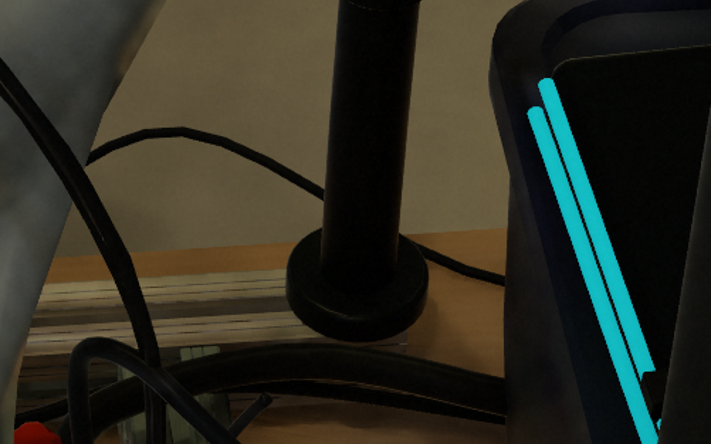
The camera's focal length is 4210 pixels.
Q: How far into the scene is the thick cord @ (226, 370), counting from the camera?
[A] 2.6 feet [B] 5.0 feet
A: B
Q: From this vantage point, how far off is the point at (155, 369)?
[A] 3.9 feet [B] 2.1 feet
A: A
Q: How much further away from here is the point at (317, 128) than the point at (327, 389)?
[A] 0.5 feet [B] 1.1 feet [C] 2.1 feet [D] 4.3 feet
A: D
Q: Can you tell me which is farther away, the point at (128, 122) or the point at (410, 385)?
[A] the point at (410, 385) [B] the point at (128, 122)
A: B
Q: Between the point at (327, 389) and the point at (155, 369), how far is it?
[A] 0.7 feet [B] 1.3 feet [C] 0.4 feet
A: B
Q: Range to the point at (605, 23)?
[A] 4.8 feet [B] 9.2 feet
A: A
